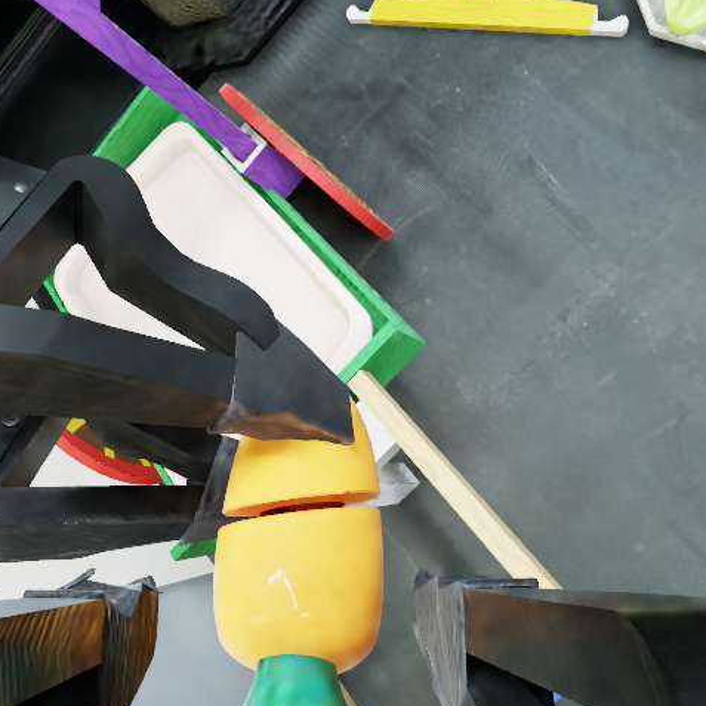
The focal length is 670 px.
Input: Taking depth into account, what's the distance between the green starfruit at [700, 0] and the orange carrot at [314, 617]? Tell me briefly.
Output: 0.397 m or so.
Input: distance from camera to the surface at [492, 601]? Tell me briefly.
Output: It's 0.099 m away.
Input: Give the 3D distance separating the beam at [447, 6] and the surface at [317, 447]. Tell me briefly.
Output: Straight line: 0.413 m.
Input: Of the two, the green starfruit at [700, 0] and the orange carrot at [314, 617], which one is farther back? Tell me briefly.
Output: Farther: the green starfruit
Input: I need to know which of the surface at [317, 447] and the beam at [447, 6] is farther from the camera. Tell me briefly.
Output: the beam at [447, 6]
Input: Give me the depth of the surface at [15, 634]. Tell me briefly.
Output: It's about 0.076 m away.
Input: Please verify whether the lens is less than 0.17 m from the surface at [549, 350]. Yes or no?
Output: no
